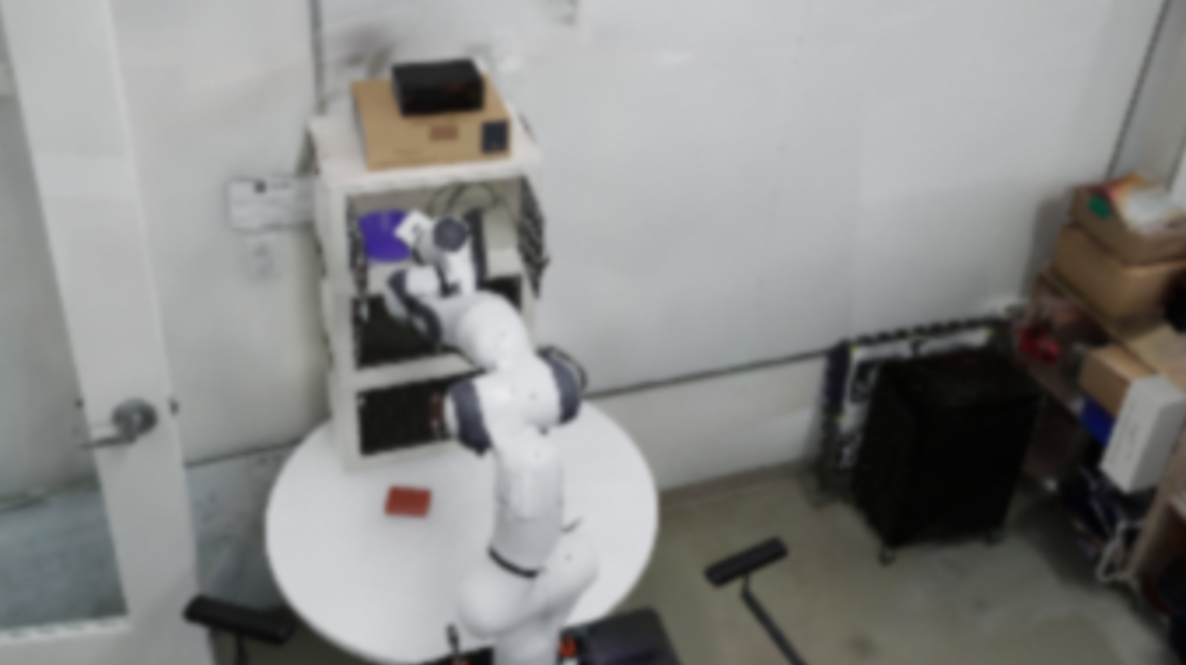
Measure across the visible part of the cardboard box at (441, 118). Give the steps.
True span: about 33.0 cm
Edge pixels: (353, 127), (510, 112)
Span in the image = sqrt((510 - 353)^2 + (127 - 112)^2) = 158 px
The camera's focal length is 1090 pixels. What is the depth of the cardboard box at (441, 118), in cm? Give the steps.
Distance = focal length * true span / span in the image = 1090 * 33.0 / 158 = 227.7 cm
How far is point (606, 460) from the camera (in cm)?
276.0
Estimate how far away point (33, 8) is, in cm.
192.4
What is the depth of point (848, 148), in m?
3.114
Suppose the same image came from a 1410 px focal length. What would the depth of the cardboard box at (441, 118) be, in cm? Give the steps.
Distance = focal length * true span / span in the image = 1410 * 33.0 / 158 = 294.5 cm
